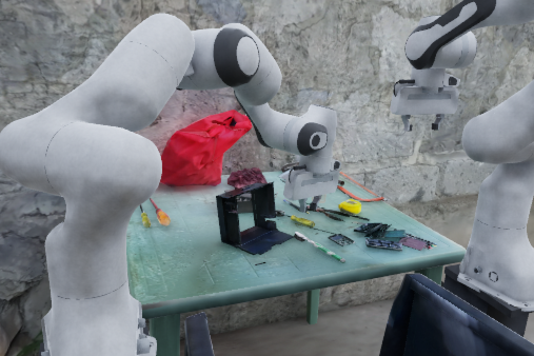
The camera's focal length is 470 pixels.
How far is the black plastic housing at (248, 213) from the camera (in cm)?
126.2
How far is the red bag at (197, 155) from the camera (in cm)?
159.8
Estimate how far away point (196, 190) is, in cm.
163.2
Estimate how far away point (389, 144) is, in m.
2.12
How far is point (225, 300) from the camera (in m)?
1.01
